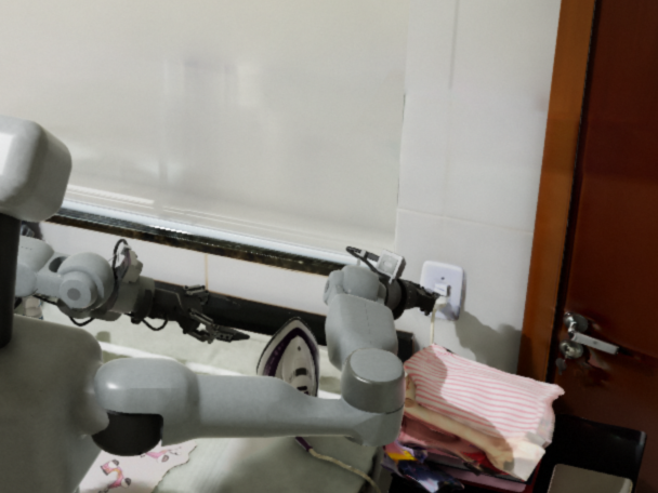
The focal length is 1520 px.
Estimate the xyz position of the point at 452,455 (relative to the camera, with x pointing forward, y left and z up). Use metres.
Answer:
(2.317, -0.189, -0.320)

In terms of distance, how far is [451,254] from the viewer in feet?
9.090

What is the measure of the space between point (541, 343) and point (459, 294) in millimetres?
177

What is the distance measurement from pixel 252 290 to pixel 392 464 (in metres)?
0.645

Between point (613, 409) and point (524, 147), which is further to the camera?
point (613, 409)

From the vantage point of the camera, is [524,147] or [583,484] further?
[524,147]

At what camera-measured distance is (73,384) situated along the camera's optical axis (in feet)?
6.818

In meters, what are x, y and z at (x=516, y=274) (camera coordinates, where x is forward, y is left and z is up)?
(2.751, -0.340, -0.050)

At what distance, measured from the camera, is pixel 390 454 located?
94.60 inches

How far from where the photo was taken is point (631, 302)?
8.903ft

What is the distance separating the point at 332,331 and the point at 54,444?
496mm

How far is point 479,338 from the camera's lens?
9.358 feet

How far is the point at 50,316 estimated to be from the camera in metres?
3.019

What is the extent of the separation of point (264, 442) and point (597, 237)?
69.7 cm

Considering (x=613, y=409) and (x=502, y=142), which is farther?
(x=613, y=409)

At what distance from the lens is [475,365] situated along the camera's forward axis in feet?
8.020

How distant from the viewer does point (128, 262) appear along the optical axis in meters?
2.467

